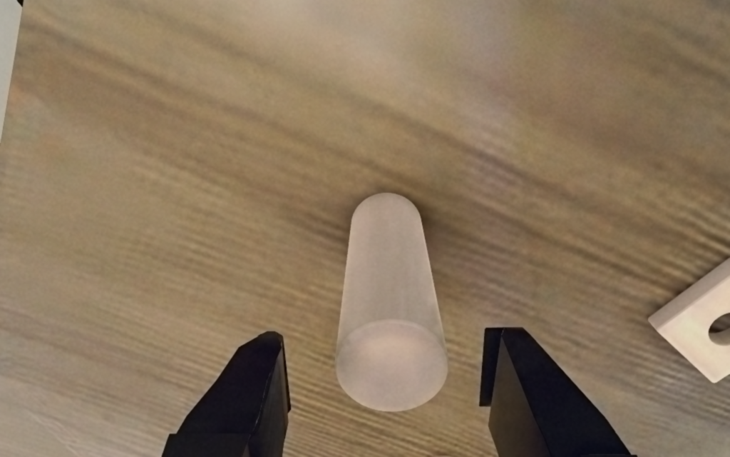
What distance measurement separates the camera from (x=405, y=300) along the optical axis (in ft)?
0.428

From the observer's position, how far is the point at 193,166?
0.656ft

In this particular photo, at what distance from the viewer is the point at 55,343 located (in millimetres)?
238

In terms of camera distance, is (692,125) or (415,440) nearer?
(692,125)

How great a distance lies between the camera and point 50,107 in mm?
191

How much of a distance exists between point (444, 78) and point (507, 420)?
0.398 feet

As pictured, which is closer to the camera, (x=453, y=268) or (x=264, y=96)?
(x=264, y=96)

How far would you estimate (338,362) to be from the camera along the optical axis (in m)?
0.126

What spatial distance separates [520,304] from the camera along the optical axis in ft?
0.732

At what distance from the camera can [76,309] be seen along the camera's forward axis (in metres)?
0.230

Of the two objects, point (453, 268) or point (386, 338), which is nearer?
point (386, 338)

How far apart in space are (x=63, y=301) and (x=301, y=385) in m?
0.116

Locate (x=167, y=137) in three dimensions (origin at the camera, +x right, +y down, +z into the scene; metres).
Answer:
(-0.077, -0.035, 0.195)

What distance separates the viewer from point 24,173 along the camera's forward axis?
203mm

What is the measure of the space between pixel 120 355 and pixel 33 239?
0.066 metres

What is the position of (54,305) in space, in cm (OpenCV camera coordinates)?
(-14.2, 3.5, 22.9)

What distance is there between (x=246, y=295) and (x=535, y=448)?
156mm

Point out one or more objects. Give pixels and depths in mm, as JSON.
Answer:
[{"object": "tall wooden cylinder", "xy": [403, 311], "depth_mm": 125}, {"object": "wooden square block", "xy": [700, 313], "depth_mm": 211}]
